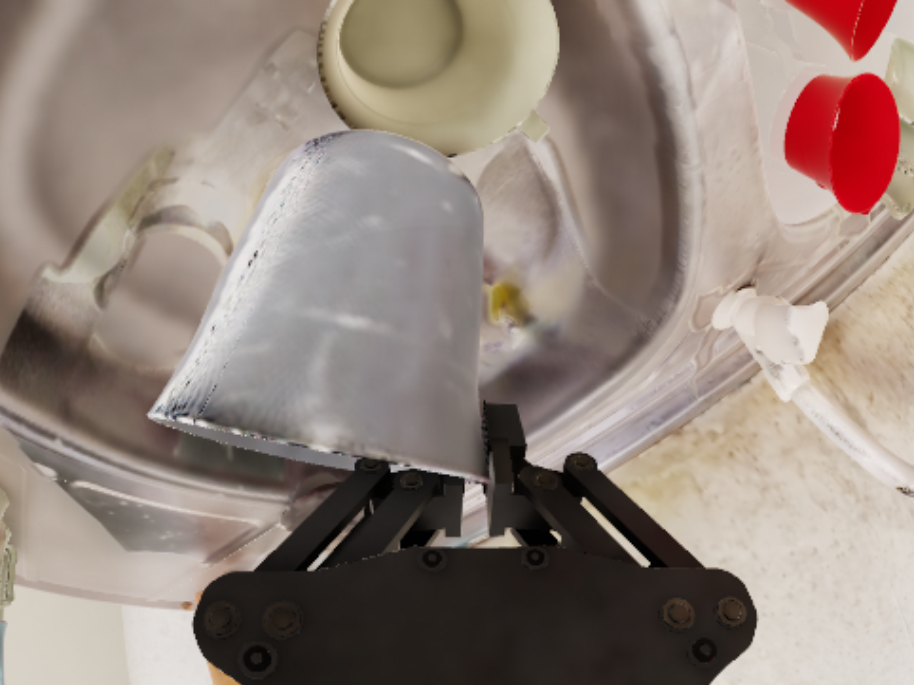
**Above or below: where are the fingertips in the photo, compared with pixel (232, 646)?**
Above.

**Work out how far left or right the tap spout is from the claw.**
Right: 250 mm.

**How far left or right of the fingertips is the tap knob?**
Right: 194 mm.

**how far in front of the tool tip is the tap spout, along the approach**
39 mm.

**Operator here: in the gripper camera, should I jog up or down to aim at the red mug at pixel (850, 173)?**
Up.

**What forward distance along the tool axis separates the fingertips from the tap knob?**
74 mm.

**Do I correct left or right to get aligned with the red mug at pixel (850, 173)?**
Right.

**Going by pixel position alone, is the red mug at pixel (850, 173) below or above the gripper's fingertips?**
Above.

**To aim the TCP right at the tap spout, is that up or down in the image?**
Down.

